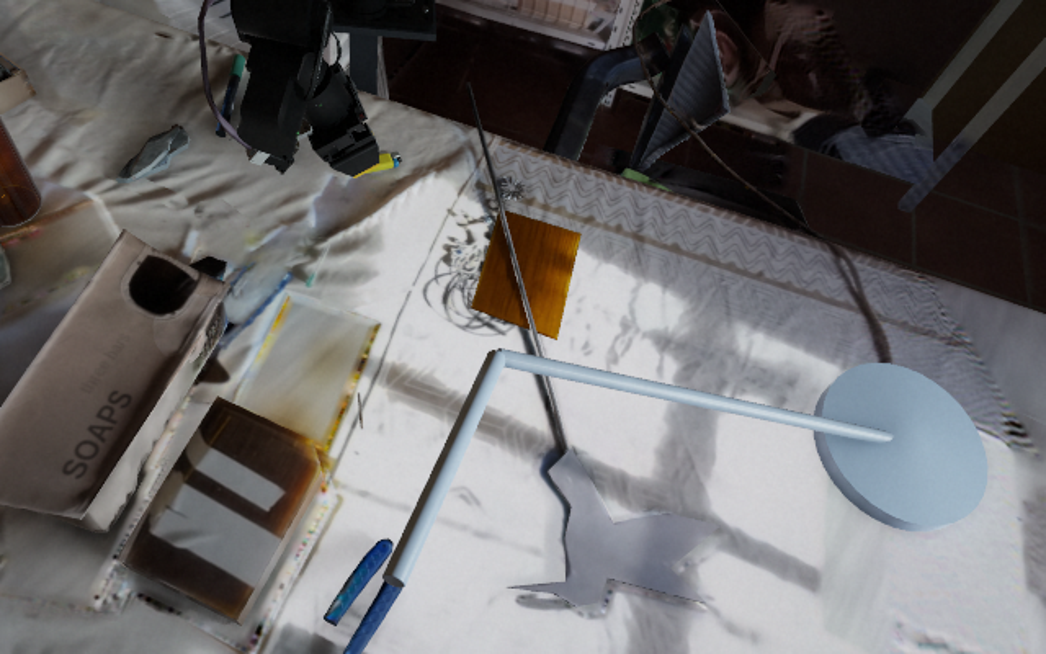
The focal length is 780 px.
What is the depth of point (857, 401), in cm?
90.4
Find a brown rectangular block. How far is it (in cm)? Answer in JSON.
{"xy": [249, 470], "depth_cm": 74.2}
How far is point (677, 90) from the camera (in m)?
1.34
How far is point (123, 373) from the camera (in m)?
0.73
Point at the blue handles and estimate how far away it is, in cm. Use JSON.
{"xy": [363, 571], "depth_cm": 71.6}
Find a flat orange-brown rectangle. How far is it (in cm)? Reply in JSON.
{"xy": [553, 268], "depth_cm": 95.9}
